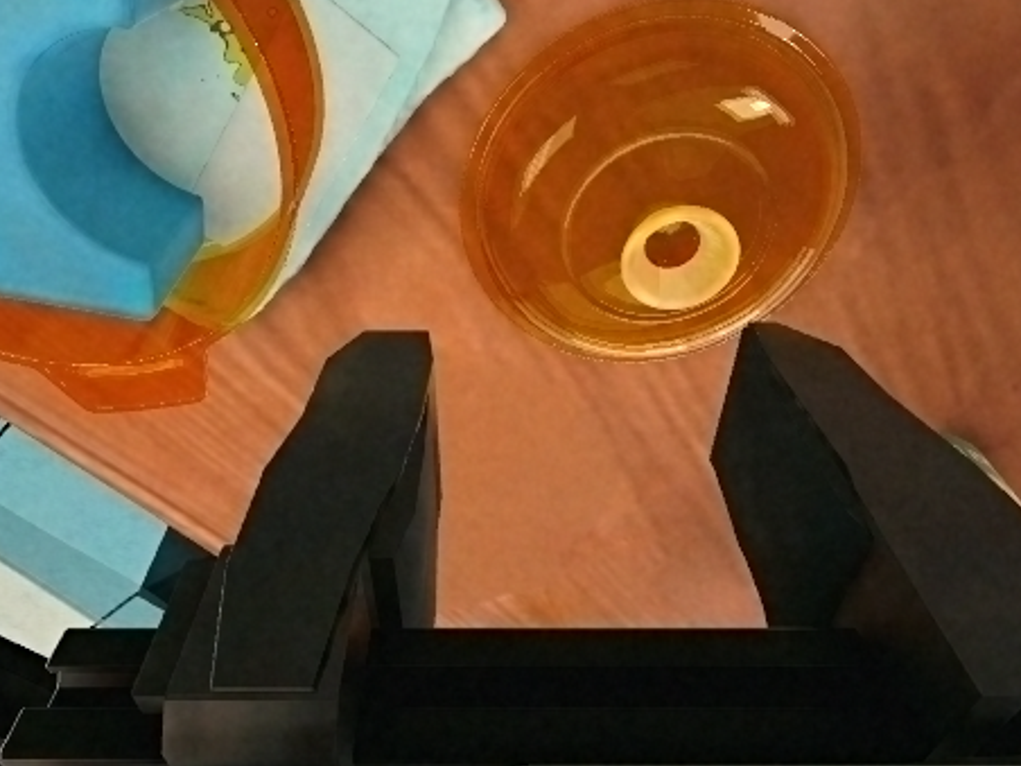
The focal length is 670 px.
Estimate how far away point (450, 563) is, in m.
0.235
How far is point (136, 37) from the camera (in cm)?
12.4
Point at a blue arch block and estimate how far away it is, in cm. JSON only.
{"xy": [23, 202], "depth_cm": 11.1}
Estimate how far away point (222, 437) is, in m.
0.197
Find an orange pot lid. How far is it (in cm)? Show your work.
Position in the image: (669, 202)
Opposite edges: (474, 271), (846, 85)
Span in pixels = √((846 - 474)² + (271 - 85)²) = 416 px
True span ≈ 8.6 cm
Depth = focal length × true span / span in pixels = 670 × 8.6 / 416 = 13.9 cm
